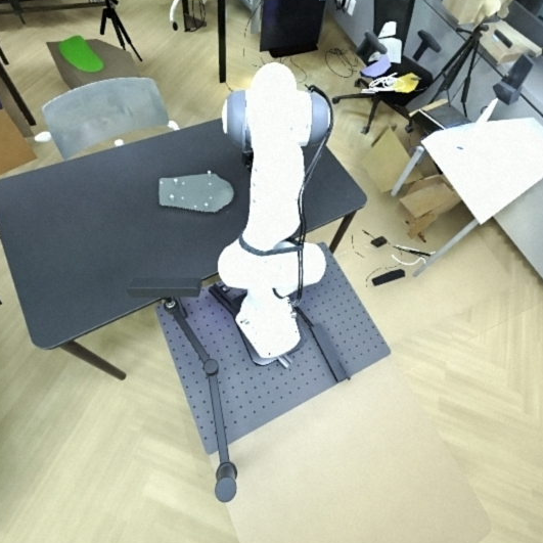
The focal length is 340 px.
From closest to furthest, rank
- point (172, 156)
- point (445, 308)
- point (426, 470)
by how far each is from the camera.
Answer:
point (426, 470)
point (172, 156)
point (445, 308)

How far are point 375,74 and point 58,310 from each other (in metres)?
2.252

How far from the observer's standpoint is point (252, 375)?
1.068m

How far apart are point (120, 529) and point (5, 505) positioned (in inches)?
18.36

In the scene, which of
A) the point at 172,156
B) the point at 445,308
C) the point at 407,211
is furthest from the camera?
the point at 407,211

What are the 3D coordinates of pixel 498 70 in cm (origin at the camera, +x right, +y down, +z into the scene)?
(139.9, -124.2, 197.5)

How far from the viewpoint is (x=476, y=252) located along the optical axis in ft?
7.500

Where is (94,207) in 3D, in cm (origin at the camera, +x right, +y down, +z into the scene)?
(-64.5, -23.9, 127.5)

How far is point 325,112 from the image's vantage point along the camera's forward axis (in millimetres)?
654

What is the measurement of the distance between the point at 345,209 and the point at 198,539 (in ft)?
4.933

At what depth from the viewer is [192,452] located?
162.5 cm

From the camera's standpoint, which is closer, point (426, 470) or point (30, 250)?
point (426, 470)

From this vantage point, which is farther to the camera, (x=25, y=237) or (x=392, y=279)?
(x=392, y=279)

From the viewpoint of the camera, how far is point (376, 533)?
94.2cm

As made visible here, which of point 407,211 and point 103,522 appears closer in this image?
point 103,522

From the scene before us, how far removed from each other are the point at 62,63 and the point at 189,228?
74.51 inches

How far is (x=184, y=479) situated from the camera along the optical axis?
1.580m

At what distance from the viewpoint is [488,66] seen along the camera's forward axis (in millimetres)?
2025

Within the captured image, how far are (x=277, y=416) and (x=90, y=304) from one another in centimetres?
68.2

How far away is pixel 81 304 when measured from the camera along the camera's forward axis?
112.1 centimetres

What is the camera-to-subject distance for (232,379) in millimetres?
1057

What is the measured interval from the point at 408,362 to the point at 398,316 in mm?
267

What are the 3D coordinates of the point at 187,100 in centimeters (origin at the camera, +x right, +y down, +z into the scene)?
(-64.0, -131.5, 259.3)
